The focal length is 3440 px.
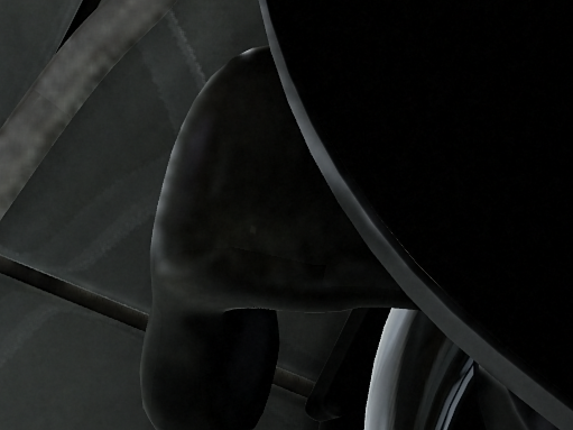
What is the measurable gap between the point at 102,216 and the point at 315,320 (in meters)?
0.046

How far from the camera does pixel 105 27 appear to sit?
620 millimetres

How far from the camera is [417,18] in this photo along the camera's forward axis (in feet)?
1.247

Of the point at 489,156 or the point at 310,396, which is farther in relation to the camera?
the point at 310,396

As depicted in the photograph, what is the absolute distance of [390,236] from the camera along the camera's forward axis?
373mm

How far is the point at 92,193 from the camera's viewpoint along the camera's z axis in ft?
2.146

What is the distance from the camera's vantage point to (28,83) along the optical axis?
0.664 meters

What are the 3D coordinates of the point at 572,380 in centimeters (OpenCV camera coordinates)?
(3.0, 1.8, 36.6)

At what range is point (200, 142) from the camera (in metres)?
0.492

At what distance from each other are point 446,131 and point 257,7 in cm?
29.5

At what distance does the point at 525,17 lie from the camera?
14.93 inches

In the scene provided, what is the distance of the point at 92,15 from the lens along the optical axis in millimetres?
623

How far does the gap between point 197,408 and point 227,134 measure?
8.0cm

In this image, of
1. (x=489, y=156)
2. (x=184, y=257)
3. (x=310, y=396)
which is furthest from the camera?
(x=310, y=396)

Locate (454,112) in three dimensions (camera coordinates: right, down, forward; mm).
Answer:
(18, -11, 376)

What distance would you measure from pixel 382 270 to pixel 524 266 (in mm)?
115

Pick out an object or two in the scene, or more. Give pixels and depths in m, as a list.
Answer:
- white cord [42,104]: 0.620 m
